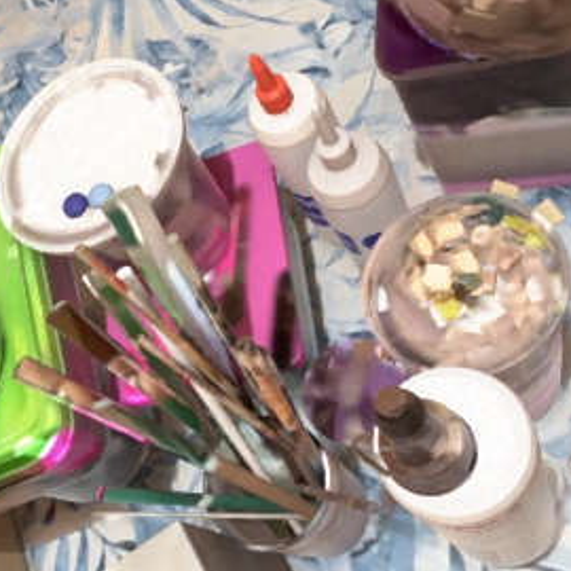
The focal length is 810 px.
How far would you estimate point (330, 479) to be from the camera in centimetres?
38.9

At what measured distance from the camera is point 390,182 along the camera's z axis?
43.1 cm

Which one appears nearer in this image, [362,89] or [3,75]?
[362,89]

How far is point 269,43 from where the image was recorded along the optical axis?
2.124 feet

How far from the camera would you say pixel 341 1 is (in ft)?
2.10

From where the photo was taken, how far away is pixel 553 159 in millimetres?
489

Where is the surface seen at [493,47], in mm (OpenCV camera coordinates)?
(93, -107, 383)

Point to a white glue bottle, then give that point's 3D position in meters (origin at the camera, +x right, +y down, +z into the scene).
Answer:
(426, 453), at (0.044, 0.053, 0.257)

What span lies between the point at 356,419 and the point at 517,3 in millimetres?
208

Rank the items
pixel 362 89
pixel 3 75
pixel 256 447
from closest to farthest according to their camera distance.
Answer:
pixel 256 447, pixel 362 89, pixel 3 75

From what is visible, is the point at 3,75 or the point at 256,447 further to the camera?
the point at 3,75

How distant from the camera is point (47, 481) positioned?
40.3cm

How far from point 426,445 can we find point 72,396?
16.9cm

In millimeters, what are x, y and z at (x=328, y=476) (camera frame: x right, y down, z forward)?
(21, 92, 387)

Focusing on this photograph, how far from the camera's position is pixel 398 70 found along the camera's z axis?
0.41 metres

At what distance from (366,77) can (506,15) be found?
25.0cm

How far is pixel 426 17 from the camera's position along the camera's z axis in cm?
39.2

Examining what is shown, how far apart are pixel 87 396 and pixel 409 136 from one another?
31.8 cm
